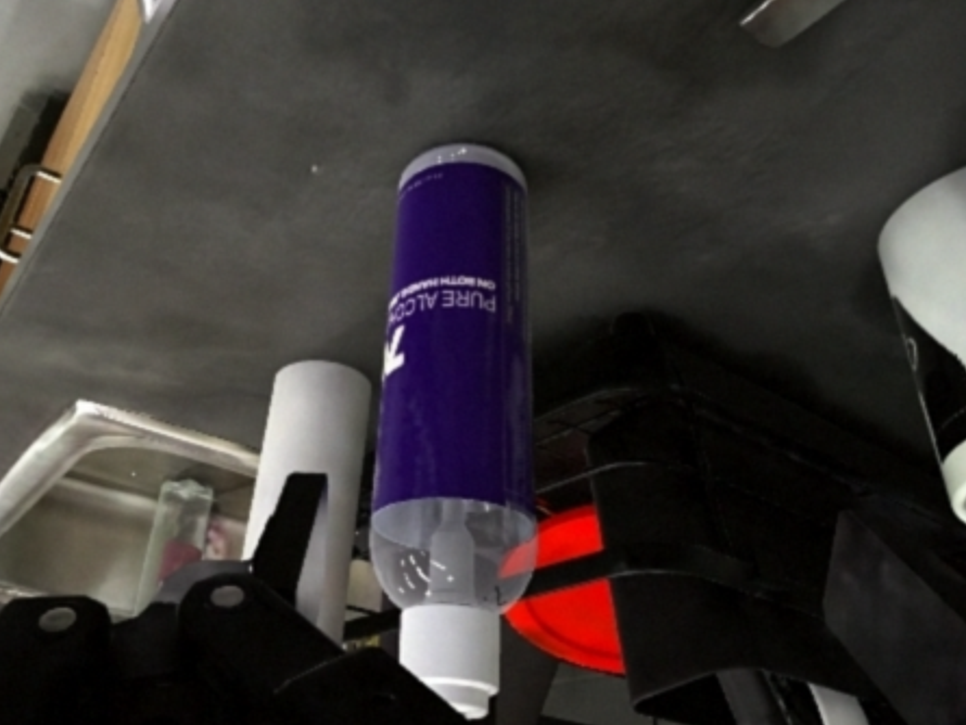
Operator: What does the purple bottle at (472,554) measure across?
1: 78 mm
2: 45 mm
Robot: 2
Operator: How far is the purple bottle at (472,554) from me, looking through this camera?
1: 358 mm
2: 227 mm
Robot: 2
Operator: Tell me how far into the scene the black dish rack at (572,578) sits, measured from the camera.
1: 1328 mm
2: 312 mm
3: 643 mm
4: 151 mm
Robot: 2
